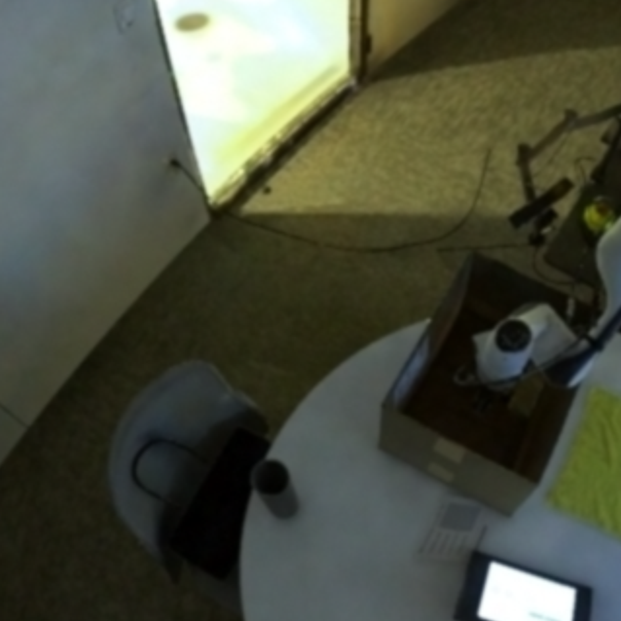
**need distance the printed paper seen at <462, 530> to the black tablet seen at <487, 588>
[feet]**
~0.5ft

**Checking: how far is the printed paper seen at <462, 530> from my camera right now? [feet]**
~4.4ft

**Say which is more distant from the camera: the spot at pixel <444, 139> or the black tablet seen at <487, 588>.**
the spot at pixel <444, 139>

